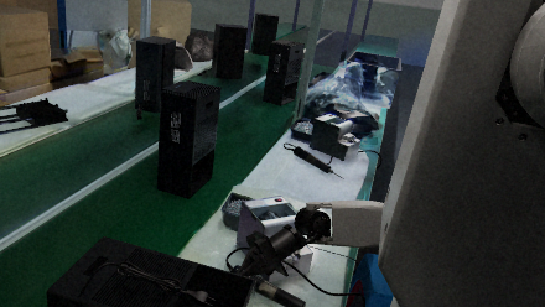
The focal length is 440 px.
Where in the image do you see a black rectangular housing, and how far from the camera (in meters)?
[112,292], 0.774 meters

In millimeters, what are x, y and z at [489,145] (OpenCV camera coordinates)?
(232, -8, 499)

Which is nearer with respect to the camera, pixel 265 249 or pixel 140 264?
pixel 140 264

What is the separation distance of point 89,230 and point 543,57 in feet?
3.756

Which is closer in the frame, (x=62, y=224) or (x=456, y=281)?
(x=456, y=281)

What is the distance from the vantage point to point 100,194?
4.580ft

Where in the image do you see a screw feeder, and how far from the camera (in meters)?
(331,131), 1.891 meters

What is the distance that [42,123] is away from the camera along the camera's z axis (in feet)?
5.831

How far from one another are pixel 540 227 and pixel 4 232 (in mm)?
1221

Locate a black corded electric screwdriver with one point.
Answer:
(283, 297)

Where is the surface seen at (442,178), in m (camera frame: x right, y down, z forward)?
(0.193, 0.030, 0.524)

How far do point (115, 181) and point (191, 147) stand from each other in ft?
1.096

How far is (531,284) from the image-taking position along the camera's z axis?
54.0 cm

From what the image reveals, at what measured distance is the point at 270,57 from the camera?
2571 mm

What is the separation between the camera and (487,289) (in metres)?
0.556

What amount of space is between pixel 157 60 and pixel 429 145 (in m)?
1.804

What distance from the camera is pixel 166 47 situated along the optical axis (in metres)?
2.123

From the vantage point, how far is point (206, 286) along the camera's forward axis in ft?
2.964

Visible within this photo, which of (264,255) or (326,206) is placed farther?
(326,206)

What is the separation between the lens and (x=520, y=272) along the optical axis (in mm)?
539
